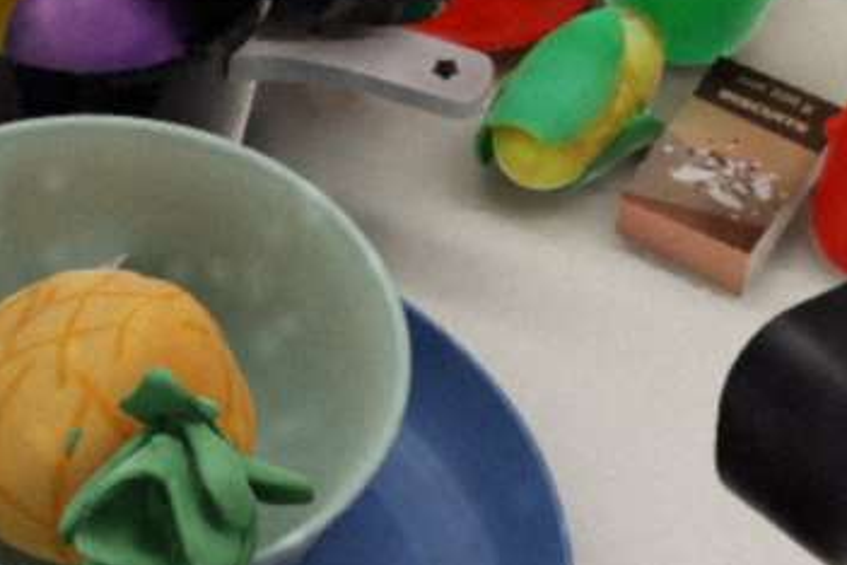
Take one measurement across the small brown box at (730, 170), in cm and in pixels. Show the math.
Real size ~ 4.8 cm
Edges: (666, 130), (795, 212)
Size in the image = sqrt((795 - 666)**2 + (212 - 130)**2) = 153 px
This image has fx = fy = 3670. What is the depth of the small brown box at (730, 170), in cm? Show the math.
Distance from the camera = focal length * real size / size in the image = 3670 * 4.8 / 153 = 115.1 cm
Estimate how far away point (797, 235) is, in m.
1.165
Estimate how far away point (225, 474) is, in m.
0.927
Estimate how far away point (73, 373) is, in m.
0.973
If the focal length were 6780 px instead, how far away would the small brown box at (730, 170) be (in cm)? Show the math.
Distance from the camera = focal length * real size / size in the image = 6780 * 4.8 / 153 = 212.7 cm
